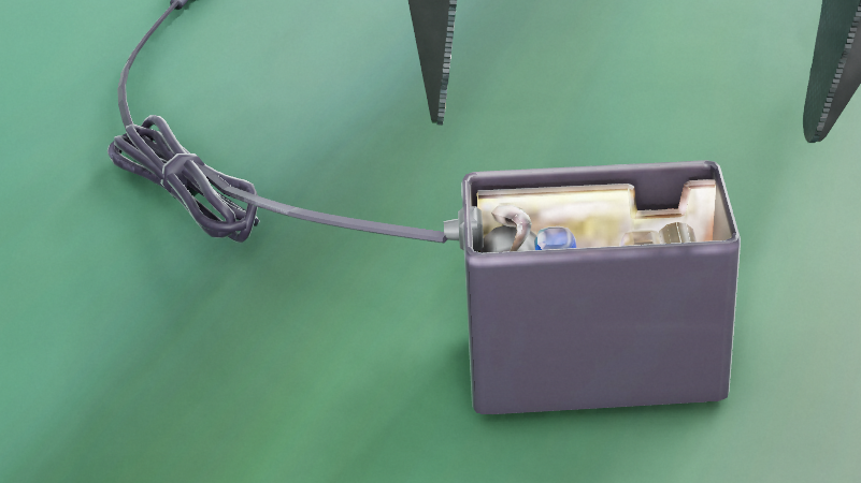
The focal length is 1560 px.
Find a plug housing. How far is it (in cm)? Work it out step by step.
Position in the image: (546, 313)
Endpoints: (466, 294), (737, 278)
Apparent span = sqrt((737 - 466)^2 + (294 - 278)^2) = 271 px
Actual span: about 4.9 cm
Distance = focal length * actual span / apparent span = 1560 * 4.9 / 271 = 28.2 cm
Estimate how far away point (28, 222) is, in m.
0.351
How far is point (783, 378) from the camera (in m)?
0.307
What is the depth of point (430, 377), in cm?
30.8
